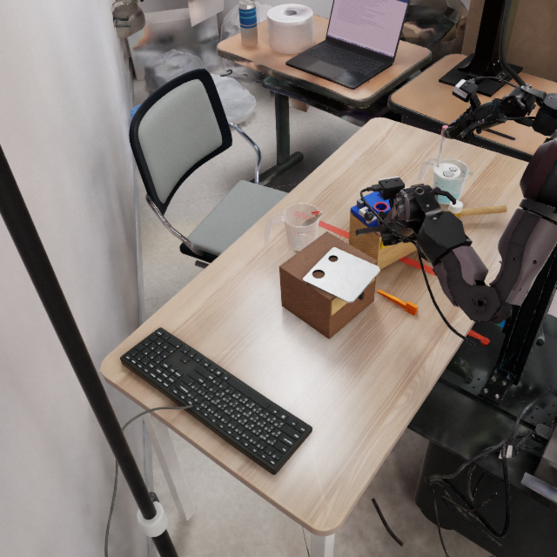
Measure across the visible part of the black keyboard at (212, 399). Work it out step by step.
Physical size ~ 12.1 cm
Opposite edges: (198, 420), (231, 373)
Size in the image = sqrt((231 - 198)**2 + (420 - 373)**2) = 57 px
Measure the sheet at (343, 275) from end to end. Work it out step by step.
Physical size ~ 12.0 cm
Opposite edges: (317, 263), (367, 286)
Size in the image = sqrt((367 - 317)**2 + (286 - 263)**2) = 55 px
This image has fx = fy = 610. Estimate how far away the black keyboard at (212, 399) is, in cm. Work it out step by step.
Depth = focal length * physical size / size in the image = 610 * 12.1 / 57 = 129.5 cm
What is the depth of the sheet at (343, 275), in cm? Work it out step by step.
Depth = focal length * physical size / size in the image = 610 * 12.0 / 55 = 133.1 cm
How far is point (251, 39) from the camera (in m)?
2.283
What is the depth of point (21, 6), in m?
1.283
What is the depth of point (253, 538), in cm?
175.9
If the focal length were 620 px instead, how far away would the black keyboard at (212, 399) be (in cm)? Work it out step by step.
Depth = focal length * physical size / size in the image = 620 * 12.1 / 57 = 131.6 cm
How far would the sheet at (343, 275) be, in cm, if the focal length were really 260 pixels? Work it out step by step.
Depth = focal length * physical size / size in the image = 260 * 12.0 / 55 = 56.7 cm
